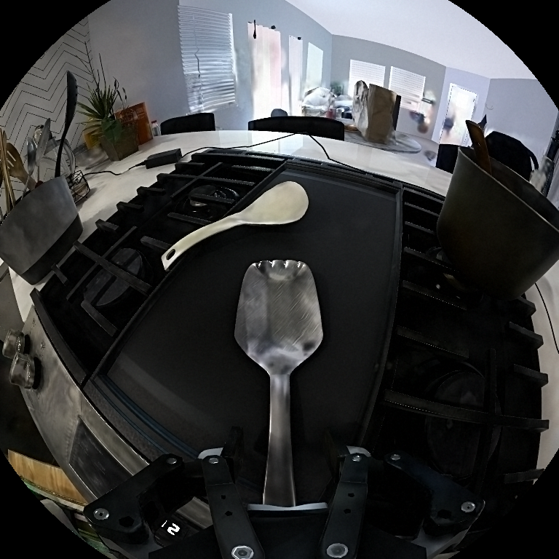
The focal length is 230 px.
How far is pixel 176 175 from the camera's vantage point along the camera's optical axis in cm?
39.5

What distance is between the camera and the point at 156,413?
142mm

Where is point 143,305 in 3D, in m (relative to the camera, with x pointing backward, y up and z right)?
(-0.199, -0.026, -0.138)

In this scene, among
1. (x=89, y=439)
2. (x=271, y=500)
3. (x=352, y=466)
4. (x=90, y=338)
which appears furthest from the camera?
(x=90, y=338)

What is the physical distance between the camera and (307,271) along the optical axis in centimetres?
20.6

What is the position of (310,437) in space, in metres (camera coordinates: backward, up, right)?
(-0.133, -0.114, 0.022)

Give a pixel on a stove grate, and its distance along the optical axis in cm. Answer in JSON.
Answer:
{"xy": [81, 249], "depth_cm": 26.2}

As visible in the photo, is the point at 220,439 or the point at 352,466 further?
the point at 220,439

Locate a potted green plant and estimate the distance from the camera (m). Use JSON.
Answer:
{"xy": [127, 144], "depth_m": 0.674}

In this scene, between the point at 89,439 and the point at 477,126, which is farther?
the point at 89,439

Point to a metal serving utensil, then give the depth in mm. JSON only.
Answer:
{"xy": [260, 327], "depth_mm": 188}

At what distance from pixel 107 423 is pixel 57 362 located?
0.403 ft

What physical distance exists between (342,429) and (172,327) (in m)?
0.169

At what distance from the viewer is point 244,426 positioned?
5.48 inches

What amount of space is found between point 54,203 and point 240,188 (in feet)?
1.216

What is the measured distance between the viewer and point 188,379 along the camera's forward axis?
0.529 feet

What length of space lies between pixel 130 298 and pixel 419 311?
0.385 metres

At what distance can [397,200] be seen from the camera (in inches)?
12.80

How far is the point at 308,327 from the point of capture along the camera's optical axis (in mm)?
183

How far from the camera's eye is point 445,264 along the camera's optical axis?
225mm

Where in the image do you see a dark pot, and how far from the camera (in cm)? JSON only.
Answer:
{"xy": [489, 224], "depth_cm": 14.7}
